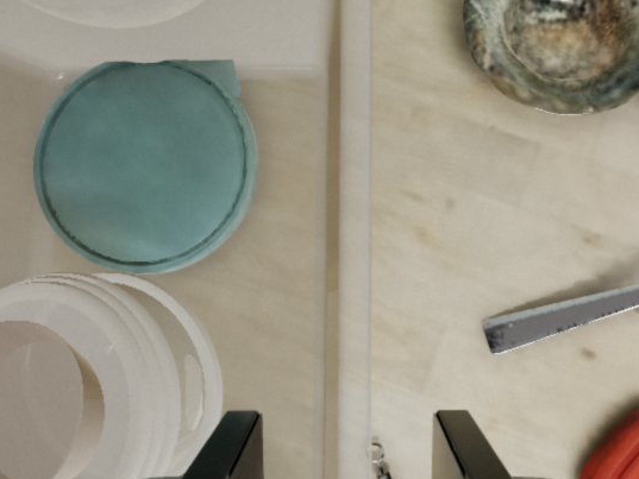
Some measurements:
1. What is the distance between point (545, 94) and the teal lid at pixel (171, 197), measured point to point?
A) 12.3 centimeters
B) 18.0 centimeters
B) 18.0 centimeters
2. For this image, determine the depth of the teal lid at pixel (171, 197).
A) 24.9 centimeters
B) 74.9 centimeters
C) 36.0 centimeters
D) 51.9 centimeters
A) 24.9 centimeters
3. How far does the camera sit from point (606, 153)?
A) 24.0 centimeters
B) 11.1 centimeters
A) 24.0 centimeters
